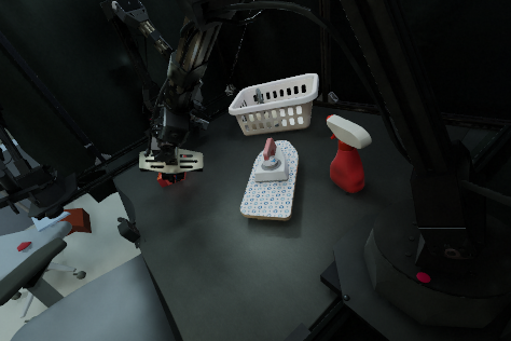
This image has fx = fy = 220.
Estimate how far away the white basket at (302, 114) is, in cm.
66.5
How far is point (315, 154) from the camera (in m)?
0.584
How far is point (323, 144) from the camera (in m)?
0.607
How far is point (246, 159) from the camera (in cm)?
66.9
